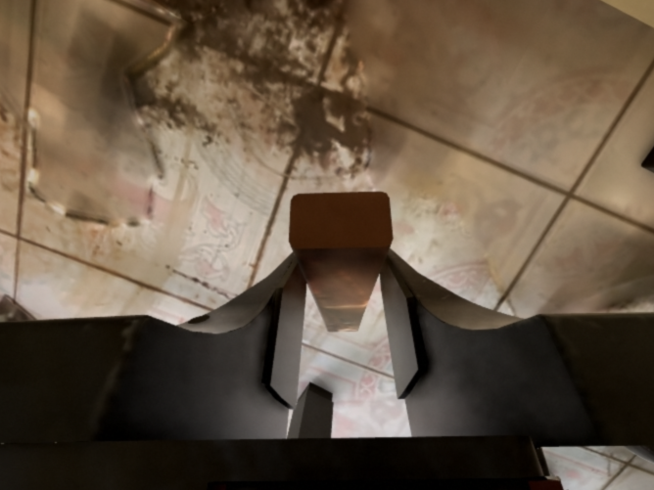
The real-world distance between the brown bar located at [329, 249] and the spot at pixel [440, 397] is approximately 2 inches.
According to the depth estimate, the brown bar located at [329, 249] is 4 inches from the camera.
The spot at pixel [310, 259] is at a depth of 4 inches.
